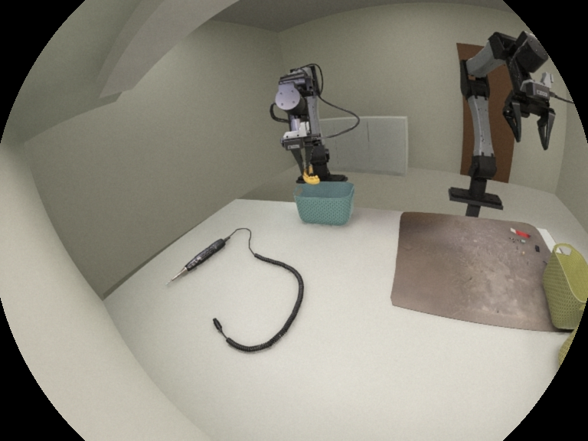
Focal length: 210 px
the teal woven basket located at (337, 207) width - 15.3cm
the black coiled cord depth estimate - 32.6cm
